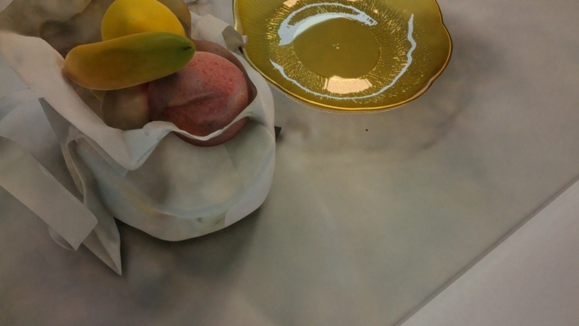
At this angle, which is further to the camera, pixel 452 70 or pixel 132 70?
pixel 452 70

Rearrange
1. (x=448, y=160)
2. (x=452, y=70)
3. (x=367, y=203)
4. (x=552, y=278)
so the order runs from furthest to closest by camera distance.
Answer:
1. (x=452, y=70)
2. (x=448, y=160)
3. (x=367, y=203)
4. (x=552, y=278)

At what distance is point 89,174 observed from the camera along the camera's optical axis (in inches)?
14.86

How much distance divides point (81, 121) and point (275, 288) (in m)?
0.210

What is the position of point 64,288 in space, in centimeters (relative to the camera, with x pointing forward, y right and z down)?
(39.3, -18.7, 10.4)

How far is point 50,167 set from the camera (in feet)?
1.463

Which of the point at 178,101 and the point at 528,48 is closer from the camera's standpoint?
the point at 178,101

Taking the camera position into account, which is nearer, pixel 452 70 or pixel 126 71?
pixel 126 71

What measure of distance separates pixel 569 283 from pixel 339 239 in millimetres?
368

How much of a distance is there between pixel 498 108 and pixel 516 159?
6.8 cm

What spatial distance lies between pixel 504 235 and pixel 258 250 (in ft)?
0.785

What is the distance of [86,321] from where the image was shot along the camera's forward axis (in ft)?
1.253

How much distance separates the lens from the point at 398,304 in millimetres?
415

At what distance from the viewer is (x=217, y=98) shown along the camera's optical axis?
1.029 feet

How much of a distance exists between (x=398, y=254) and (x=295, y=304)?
0.353ft

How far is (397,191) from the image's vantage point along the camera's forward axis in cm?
47.2

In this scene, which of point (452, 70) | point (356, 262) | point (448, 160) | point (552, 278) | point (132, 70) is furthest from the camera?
point (452, 70)

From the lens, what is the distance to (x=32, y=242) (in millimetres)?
409

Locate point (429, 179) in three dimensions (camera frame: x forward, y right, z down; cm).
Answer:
(48.3, 14.3, 1.6)

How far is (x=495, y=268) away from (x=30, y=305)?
35.4cm

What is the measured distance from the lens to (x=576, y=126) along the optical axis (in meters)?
0.538

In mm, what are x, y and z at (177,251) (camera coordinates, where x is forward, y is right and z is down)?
(418, -99, 79)

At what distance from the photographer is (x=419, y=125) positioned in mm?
516
